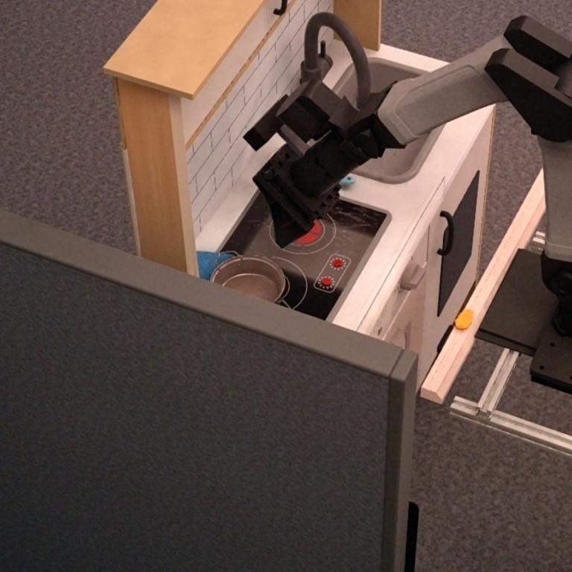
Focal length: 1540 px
(1) Is the spot at pixel 391,484 nearer the camera than the spot at pixel 68,68, or is it the reverse?
(A) the spot at pixel 68,68
(B) the spot at pixel 391,484
Solution: B
(2) Estimate how far from the lens the oven knob near 413,275 is.
(A) 0.5 meters
(B) 2.2 meters
(C) 0.2 meters
(D) 1.0 meters
Solution: B
(3) Work out how far the spot at pixel 112,181 is from the camera's viewpoint.
(A) 3.1 meters
(B) 5.7 meters
Solution: A
(4) what is distance of the spot at pixel 491,246 to the camera
(A) 3.0 meters
(B) 0.8 meters
(C) 1.5 meters
(D) 0.4 meters
Solution: A
(5) What's the spatial distance between the oven knob near 413,275 and the spot at pixel 491,246?
(A) 0.9 meters
(B) 0.5 meters
Solution: A
